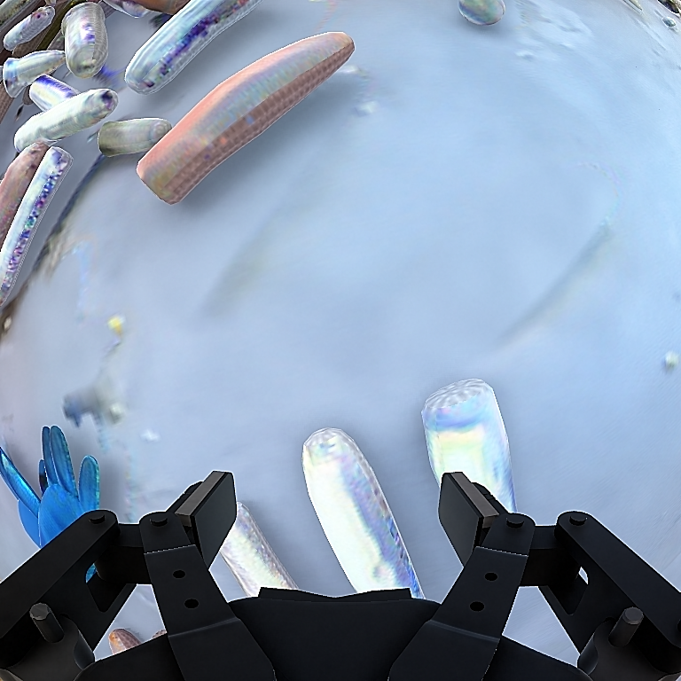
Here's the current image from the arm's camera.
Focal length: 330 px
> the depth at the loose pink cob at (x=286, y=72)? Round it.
Roughly 16 cm.
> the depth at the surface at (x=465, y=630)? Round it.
Roughly 3 cm.
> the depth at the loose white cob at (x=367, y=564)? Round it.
Roughly 17 cm.
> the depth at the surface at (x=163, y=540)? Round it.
Roughly 6 cm.
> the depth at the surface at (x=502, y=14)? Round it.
Roughly 18 cm.
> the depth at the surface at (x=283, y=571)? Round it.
Roughly 19 cm.
